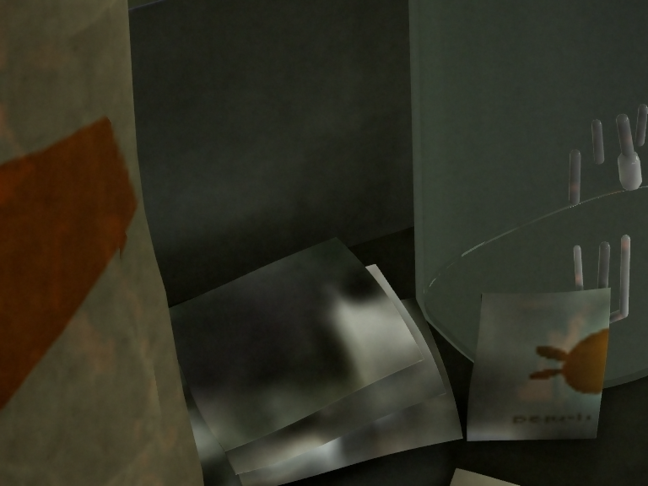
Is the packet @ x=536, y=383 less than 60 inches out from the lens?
yes

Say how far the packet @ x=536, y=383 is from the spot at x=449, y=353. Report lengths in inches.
The actual distance between the packet @ x=536, y=383 and the spot at x=449, y=353 is close to 1.7 inches.

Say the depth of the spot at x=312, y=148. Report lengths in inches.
The camera is separated from the spot at x=312, y=148 by 26.1 inches.

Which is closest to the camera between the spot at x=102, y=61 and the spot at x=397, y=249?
Between the spot at x=102, y=61 and the spot at x=397, y=249, the one that comes first in depth is the spot at x=102, y=61.

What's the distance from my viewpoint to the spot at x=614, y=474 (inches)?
In camera coordinates, the spot at x=614, y=474 has a depth of 24.8 inches.

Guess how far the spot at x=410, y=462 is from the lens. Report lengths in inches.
Measured from the camera, the spot at x=410, y=462 is 25.0 inches away.

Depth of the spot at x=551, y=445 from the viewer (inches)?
From the viewpoint of this photo, the spot at x=551, y=445 is 25.1 inches away.

